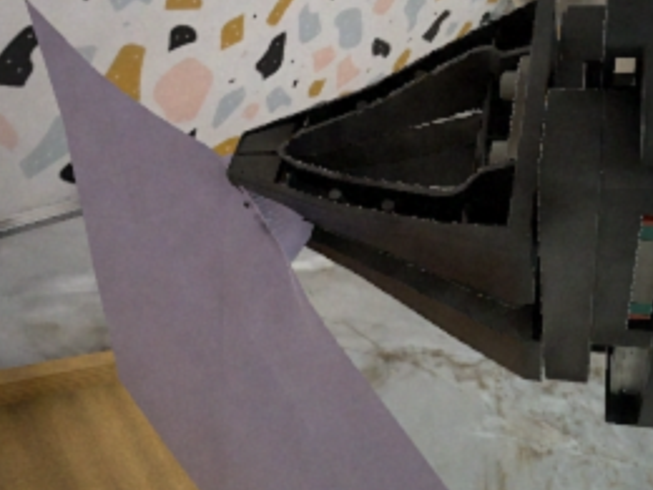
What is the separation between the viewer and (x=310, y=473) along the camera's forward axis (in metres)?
0.195

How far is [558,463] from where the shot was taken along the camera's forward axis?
0.497 meters

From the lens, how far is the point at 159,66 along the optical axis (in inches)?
21.02

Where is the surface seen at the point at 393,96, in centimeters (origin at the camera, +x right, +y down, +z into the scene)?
(1.5, -3.3, 16.3)

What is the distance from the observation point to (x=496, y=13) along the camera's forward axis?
903 mm

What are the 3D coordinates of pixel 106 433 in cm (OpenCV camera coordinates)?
(-10.6, 9.2, 38.1)

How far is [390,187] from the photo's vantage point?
0.146 meters

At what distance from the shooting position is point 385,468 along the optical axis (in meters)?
0.142

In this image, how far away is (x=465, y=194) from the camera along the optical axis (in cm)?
13.6

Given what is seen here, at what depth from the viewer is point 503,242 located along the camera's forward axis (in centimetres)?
12.3

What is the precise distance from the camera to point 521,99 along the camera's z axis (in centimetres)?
13.9

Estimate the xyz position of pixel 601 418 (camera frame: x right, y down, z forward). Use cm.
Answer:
(21.0, 13.2, 55.2)

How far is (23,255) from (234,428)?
0.871ft

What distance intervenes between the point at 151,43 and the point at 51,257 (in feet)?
0.520

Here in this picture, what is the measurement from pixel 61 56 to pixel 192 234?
2.66 inches
